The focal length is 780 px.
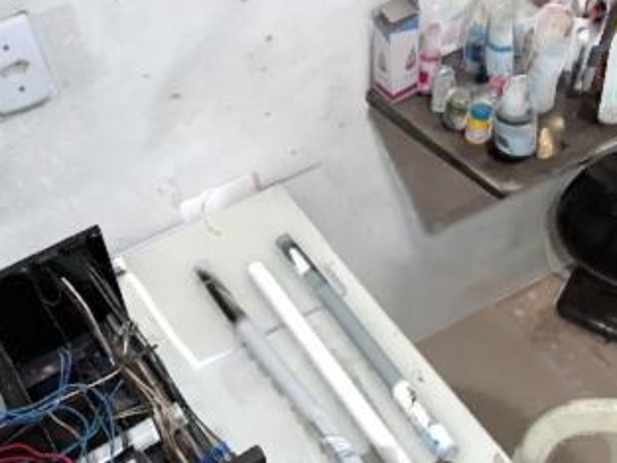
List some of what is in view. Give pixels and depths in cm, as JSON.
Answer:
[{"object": "fluorescent tube", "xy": [318, 424], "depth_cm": 90.5}, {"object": "white bottle", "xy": [495, 48], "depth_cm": 115.9}]

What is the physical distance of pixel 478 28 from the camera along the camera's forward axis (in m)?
1.18

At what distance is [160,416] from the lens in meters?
0.72

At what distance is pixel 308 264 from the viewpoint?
1105mm

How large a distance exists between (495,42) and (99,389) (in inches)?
28.88

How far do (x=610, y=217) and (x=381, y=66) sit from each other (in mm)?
760

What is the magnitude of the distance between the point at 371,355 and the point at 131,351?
308 millimetres

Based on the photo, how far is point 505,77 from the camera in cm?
113.7

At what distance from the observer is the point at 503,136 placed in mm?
1083

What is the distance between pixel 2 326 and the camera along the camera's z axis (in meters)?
0.84

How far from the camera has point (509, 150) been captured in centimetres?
110.5

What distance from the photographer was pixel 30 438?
72.1cm

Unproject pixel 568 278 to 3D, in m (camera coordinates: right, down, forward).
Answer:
(0.639, 0.122, 2.027)

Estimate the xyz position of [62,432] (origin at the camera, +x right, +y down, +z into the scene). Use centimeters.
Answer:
(-31.4, 25.6, 94.6)
